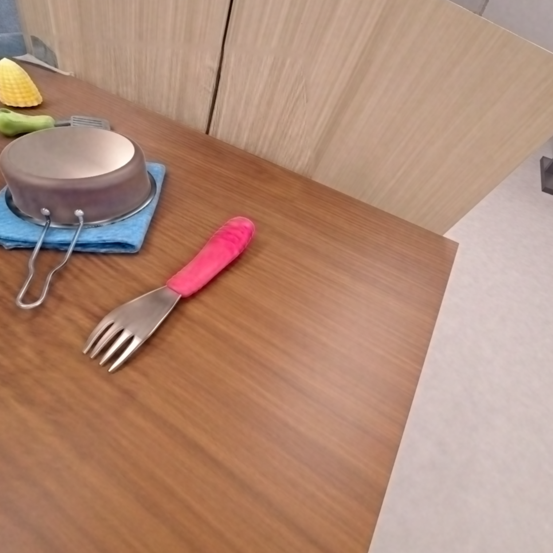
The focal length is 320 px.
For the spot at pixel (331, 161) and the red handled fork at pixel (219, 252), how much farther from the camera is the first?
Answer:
Something like 8.8 cm.
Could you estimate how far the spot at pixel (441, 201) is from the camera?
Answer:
The camera is 26.7 cm from the spot at pixel (441, 201).
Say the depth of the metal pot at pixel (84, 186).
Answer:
Depth: 20.0 cm.
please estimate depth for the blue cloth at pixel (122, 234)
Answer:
Its depth is about 20.9 cm.
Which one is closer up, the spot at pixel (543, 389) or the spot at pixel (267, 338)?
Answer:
It looks like the spot at pixel (267, 338) is nearer.
